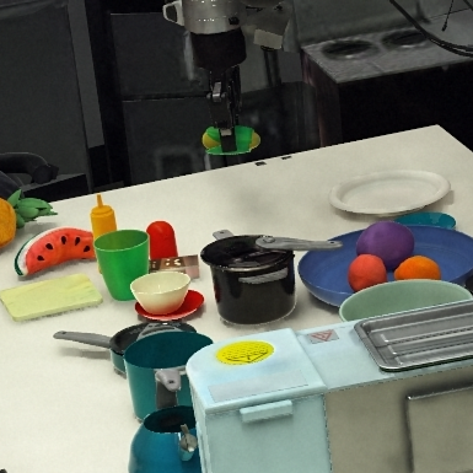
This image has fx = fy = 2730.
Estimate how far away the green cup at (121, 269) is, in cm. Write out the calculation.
True size ≈ 10.2 cm
Opposite edges: (121, 230), (121, 301)
Apparent size = 301 − 230 = 71 px
Distance from the camera = focal length × true size / apparent size = 2730 × 10.2 / 71 = 392.2 cm
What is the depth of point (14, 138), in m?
5.255
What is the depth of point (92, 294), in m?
3.749
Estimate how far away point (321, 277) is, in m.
3.712
